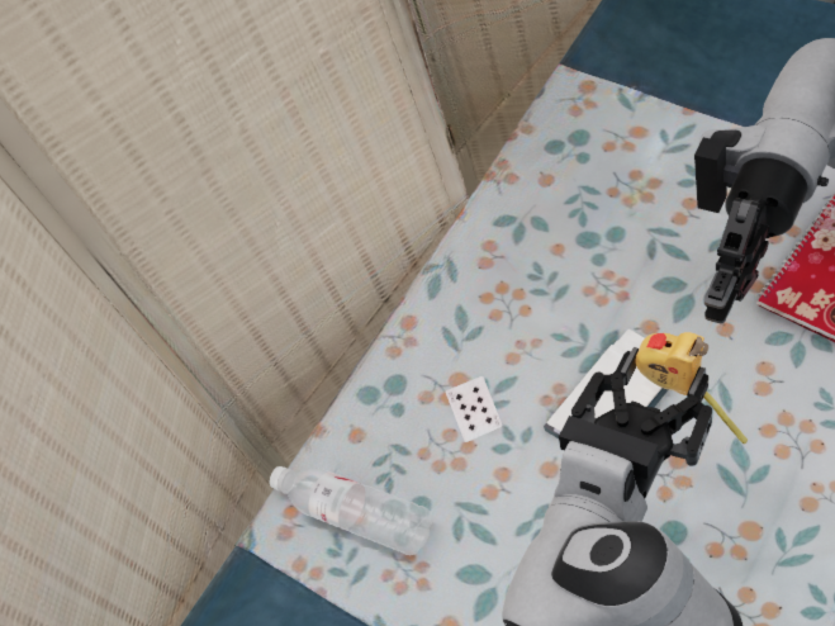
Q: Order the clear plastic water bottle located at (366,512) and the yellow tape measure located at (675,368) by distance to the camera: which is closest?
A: The yellow tape measure
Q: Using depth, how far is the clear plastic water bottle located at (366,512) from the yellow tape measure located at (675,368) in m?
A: About 0.45 m
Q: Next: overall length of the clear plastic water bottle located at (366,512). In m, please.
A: About 0.22 m
